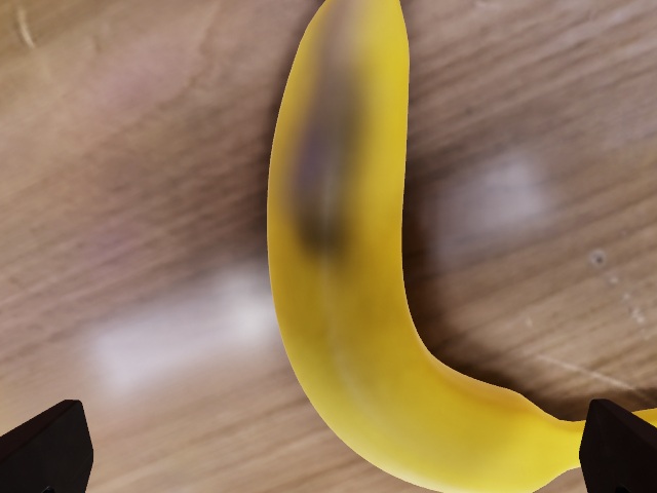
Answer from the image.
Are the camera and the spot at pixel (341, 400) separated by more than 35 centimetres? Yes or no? No
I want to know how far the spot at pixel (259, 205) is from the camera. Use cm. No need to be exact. That's 19 centimetres.
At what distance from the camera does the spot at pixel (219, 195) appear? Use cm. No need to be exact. Looks like 19 centimetres.
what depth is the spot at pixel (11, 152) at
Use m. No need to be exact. The camera is 0.19 metres from the spot at pixel (11, 152).
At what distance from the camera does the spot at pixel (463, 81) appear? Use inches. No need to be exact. Depth: 7 inches.
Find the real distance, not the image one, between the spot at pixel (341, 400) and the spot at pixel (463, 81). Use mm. About 97 millimetres.
